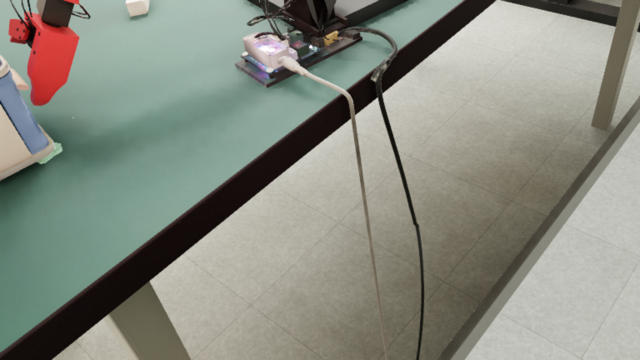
distance from camera to the cable located at <361, 174> (m)? Return JSON. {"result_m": 0.54}
Work out how far point <393, 157> is from the camera's viewpoint. I need it in m. Return JSON. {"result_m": 1.55}
What's the z-distance of point <267, 314> from the camera (m)? Return JSON. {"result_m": 1.22}
